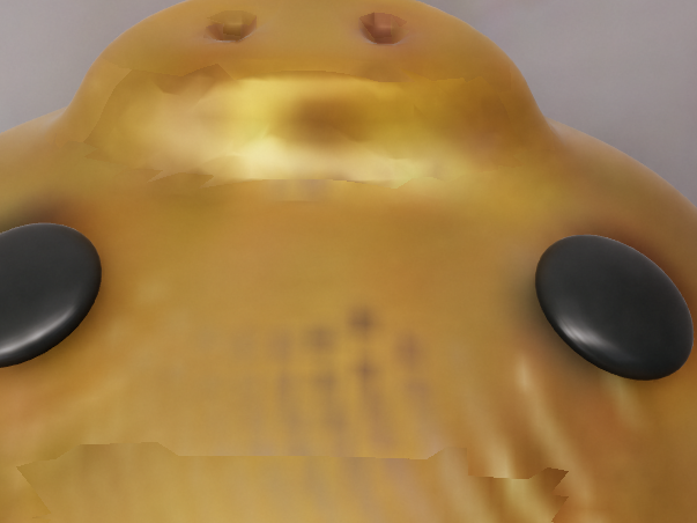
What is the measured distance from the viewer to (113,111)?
0.108m

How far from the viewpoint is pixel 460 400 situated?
0.305 ft

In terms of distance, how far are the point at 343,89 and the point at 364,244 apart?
1.3 centimetres

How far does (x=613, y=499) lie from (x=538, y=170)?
0.030m

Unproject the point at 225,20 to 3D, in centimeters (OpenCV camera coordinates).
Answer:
(-1.0, -2.0, 11.4)

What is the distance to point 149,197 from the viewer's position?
0.104m

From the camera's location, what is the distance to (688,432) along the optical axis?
98 mm

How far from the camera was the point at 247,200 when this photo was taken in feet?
0.338

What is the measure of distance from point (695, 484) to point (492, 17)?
109 mm

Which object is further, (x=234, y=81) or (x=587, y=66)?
(x=587, y=66)

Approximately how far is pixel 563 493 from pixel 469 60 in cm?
3.7

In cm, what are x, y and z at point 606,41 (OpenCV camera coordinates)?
(3.6, -3.1, 19.3)

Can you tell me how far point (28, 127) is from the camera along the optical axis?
123 mm

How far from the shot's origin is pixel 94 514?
0.291 feet

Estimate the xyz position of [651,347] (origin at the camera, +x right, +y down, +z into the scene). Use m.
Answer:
(0.022, 0.006, 0.098)

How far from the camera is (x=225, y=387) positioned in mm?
92

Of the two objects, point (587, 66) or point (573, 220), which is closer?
point (573, 220)

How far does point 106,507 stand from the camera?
8.9cm

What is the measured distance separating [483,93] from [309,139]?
0.015 meters
